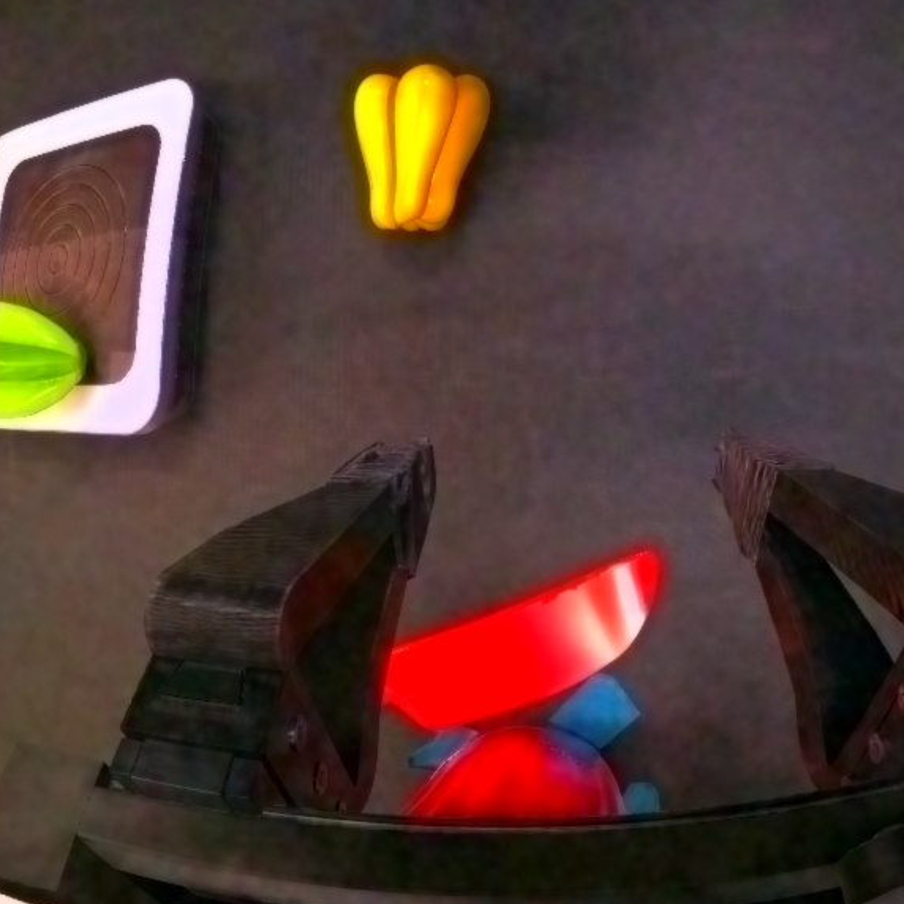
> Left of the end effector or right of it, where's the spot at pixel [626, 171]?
Right
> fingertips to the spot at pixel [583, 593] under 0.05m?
Nope
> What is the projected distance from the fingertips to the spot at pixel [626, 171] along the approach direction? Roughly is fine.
0.13m
